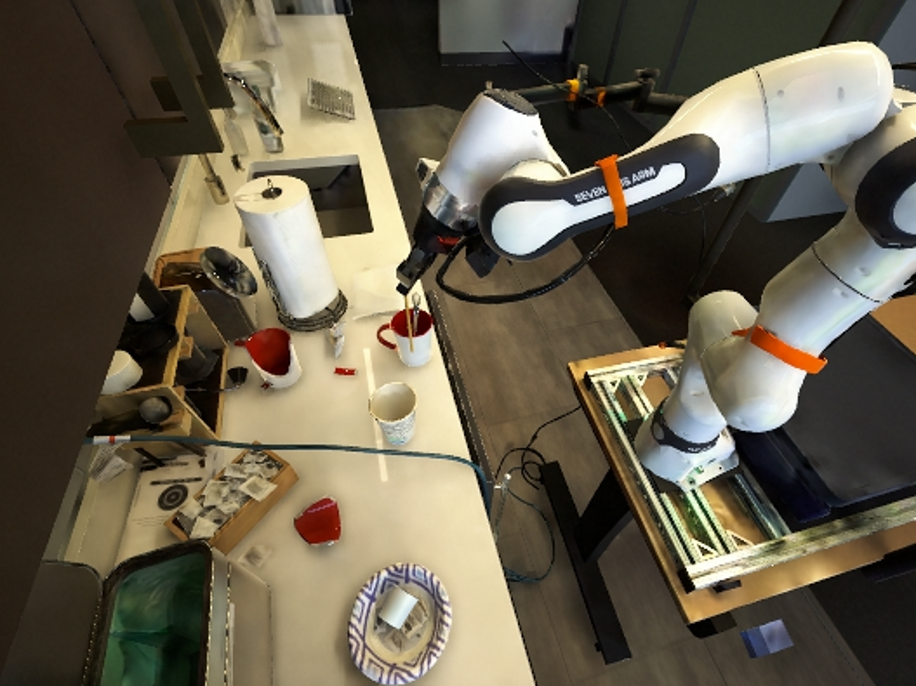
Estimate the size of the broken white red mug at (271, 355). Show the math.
Actual span ≈ 13.0 cm
Edges: (262, 330), (284, 387)
Apparent span = √((284 - 262)² + (387 - 330)²) = 61 px
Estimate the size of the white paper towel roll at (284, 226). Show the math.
Actual span ≈ 30.7 cm
Edges: (263, 177), (320, 310)
Apparent span = √((320 - 263)² + (310 - 177)²) = 145 px
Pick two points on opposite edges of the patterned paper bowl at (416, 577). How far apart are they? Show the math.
Actual span ≈ 15.3 cm
Edges: (348, 623), (451, 623)
Apparent span = 451 - 348 = 103 px
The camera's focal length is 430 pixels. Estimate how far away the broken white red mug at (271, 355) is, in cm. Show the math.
Distance = focal length · actual span / apparent span = 430 · 13.0 / 61 = 91.6 cm
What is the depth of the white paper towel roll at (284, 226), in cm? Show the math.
Distance = focal length · actual span / apparent span = 430 · 30.7 / 145 = 91.0 cm
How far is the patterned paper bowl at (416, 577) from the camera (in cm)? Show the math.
Distance = focal length · actual span / apparent span = 430 · 15.3 / 103 = 63.9 cm
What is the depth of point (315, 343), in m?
1.02
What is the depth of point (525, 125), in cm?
50.9
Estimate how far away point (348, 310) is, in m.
1.10
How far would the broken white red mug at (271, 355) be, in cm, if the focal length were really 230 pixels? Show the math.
Distance = focal length · actual span / apparent span = 230 · 13.0 / 61 = 49.0 cm
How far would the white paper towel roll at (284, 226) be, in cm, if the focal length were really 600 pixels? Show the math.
Distance = focal length · actual span / apparent span = 600 · 30.7 / 145 = 127.0 cm
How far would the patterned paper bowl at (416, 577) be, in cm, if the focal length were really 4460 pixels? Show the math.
Distance = focal length · actual span / apparent span = 4460 · 15.3 / 103 = 662.5 cm
